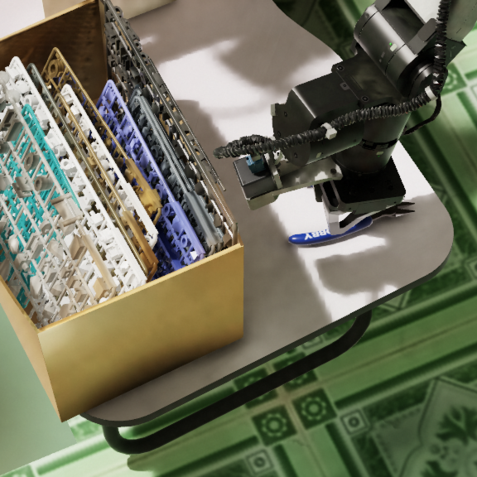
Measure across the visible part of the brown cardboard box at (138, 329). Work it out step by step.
Real size ~ 20.3 cm
Edge pixels: (24, 350), (243, 311)
Size in the image = sqrt((243 - 24)**2 + (350 - 311)**2) = 222 px
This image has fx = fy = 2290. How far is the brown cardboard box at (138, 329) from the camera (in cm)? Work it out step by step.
Distance = focal length * real size / size in the image = 2290 * 20.3 / 222 = 209.4 cm
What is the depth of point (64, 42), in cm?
216.2
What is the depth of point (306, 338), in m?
2.142
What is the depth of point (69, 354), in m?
2.002
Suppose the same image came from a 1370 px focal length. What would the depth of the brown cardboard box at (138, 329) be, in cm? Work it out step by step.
Distance = focal length * real size / size in the image = 1370 * 20.3 / 222 = 125.3 cm
